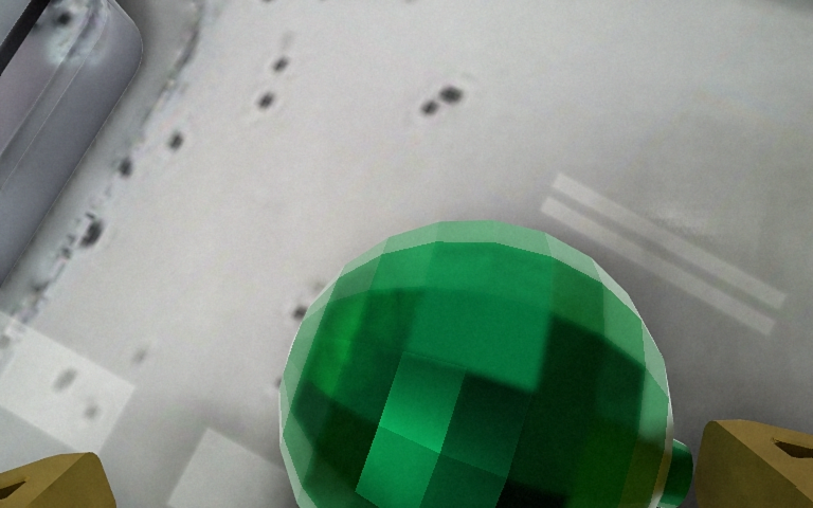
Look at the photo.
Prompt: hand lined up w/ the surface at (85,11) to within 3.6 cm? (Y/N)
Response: N

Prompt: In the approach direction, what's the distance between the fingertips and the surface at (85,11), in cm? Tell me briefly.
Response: The surface at (85,11): 5.6 cm.

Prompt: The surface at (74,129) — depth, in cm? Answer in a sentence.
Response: I'd estimate 12.4 cm.

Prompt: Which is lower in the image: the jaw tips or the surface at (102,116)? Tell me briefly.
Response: The jaw tips are lower in the image.

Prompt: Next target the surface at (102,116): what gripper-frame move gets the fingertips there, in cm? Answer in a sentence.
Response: The surface at (102,116) is 5.8 cm to the left, 3.1 cm up and 6.0 cm forward.

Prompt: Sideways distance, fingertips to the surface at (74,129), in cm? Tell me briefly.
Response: From here, 6.1 cm to the left.

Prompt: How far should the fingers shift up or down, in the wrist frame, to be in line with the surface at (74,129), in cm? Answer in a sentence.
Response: Go 3.1 cm up.

